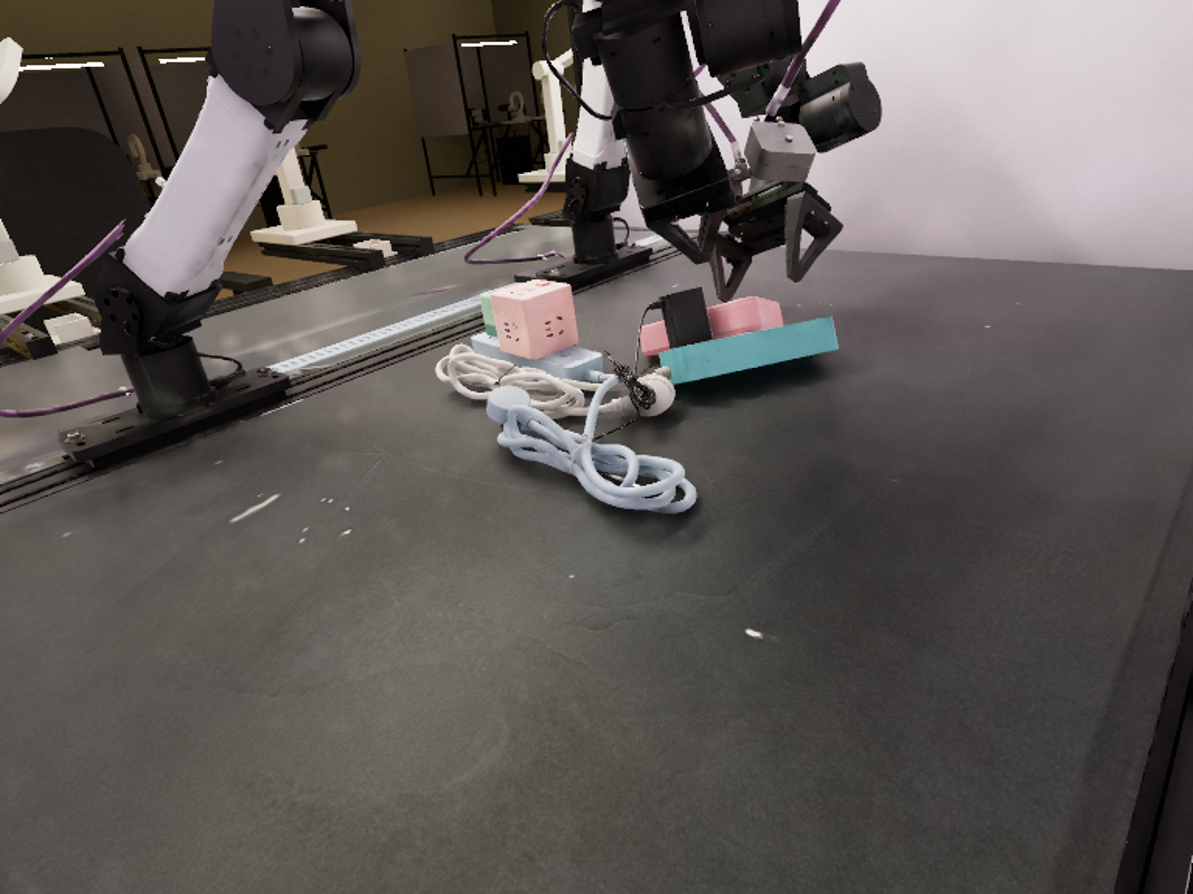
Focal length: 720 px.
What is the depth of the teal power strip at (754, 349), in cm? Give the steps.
Actual size ≈ 16.9 cm
Opposite edges: (654, 370), (835, 333)
Apparent size = √((835 - 654)² + (370 - 333)²) = 185 px
Distance = focal length × actual size / apparent size = 720 × 16.9 / 185 = 65.8 cm
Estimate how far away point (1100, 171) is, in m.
0.89
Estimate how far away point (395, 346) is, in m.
0.87
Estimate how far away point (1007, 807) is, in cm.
26.7
